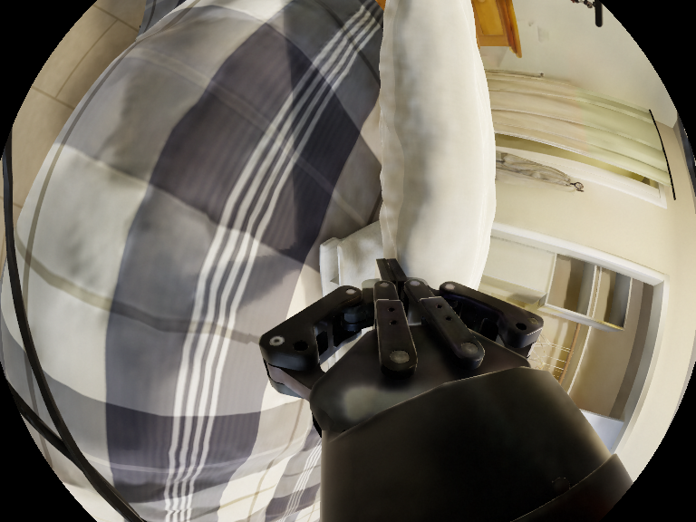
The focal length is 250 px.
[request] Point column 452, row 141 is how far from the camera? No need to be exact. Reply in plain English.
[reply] Point column 452, row 141 is at a depth of 0.12 metres.
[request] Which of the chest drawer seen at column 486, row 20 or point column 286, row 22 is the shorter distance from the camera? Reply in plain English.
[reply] In this photo, of the chest drawer seen at column 486, row 20 and point column 286, row 22, the one closer to the camera is point column 286, row 22.
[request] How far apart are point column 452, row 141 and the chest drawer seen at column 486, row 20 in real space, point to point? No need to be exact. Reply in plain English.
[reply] From point column 452, row 141 to the chest drawer seen at column 486, row 20 it is 1.56 metres.
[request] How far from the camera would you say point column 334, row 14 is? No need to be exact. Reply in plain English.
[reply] The camera sees point column 334, row 14 at a depth of 0.16 metres.
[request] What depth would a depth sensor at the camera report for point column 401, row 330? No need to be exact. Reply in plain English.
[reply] Along the camera's viewing axis, point column 401, row 330 is 0.09 metres out.
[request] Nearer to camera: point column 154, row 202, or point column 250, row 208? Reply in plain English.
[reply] Between point column 154, row 202 and point column 250, row 208, the one more in the foreground is point column 154, row 202.
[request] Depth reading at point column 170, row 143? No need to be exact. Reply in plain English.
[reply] Along the camera's viewing axis, point column 170, row 143 is 0.11 metres out.
